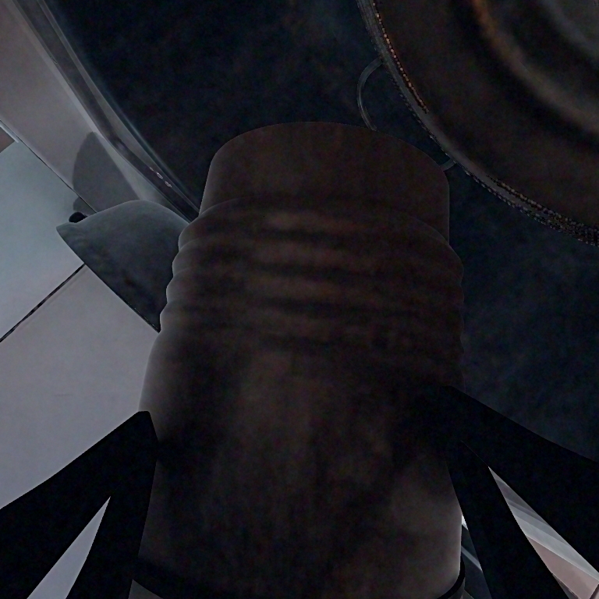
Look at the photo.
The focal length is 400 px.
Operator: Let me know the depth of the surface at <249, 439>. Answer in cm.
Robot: 10.2 centimetres
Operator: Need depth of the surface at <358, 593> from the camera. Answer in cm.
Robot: 9.6 centimetres
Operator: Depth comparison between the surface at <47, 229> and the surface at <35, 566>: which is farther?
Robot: the surface at <47, 229>
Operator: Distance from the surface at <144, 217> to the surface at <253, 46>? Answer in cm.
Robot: 16.8 centimetres
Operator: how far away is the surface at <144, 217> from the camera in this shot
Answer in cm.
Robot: 35.7 centimetres
